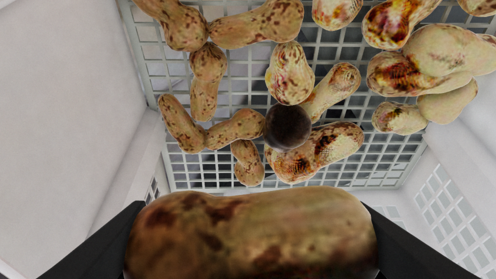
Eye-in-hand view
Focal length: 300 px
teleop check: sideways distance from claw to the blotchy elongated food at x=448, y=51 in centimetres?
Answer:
It comes to 13.7 centimetres to the right.
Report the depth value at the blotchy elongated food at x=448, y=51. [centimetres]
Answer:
Looks like 19.7 centimetres.
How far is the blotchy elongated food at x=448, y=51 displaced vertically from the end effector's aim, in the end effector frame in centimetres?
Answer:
1.3 centimetres up in the wrist view.
